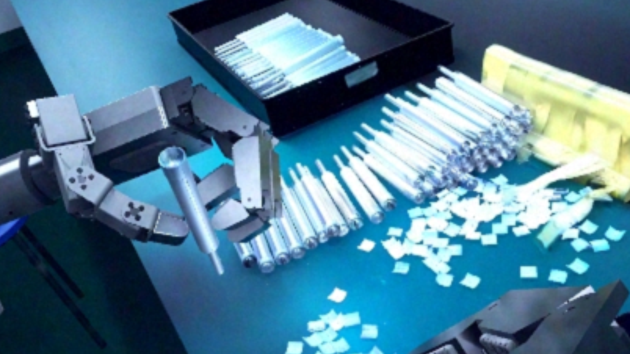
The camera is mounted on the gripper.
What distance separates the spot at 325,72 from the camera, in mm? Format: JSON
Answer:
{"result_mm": 911}
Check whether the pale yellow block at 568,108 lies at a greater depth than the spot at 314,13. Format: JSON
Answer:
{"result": false}
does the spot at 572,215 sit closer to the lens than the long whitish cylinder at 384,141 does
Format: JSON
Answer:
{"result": true}
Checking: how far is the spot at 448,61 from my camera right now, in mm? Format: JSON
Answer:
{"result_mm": 968}
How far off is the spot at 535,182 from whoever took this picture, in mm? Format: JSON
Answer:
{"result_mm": 683}
